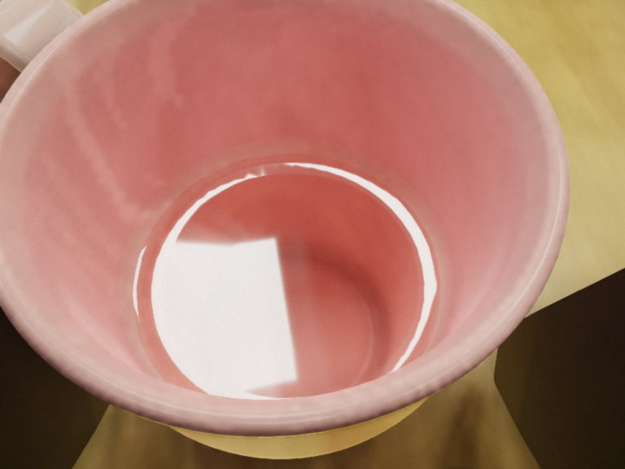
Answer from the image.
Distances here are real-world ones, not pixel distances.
How far are the spot at (155,173) and the spot at (107,152) from each other? Answer: 13 mm
Determine whether the spot at (164,22) is positioned at a distance of less than 30 mm from the camera. Answer: Nope
quick q: the spot at (333,47) farther from cam than the spot at (207,453)? Answer: Nope
Determine whether the spot at (107,152) is positioned farther from the camera than the spot at (15,285). Answer: Yep
Give me the range from the camera to the spot at (373,121). Answer: 90 mm
Is the spot at (155,173) in excess of 40 mm from the lens? Answer: Yep
